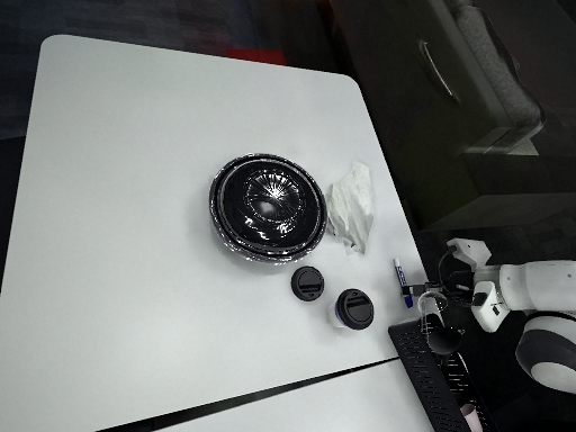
Straight-line distance, the point at (194, 344) to the small black lid seen at (305, 285): 25.7 cm.
Out of the point at (194, 344) and the white tissue seen at (356, 204), closest to the camera is the point at (194, 344).
distance from the black spoon seen at (438, 342) to the black bowl seen at (266, 186) is roughly 43.6 cm
Of the small black lid seen at (305, 285) and the clear spoon seen at (431, 300), the one farther from the camera is the small black lid.
The point at (84, 96) sits deeper in the scene than the point at (42, 293), by 19.2 cm.
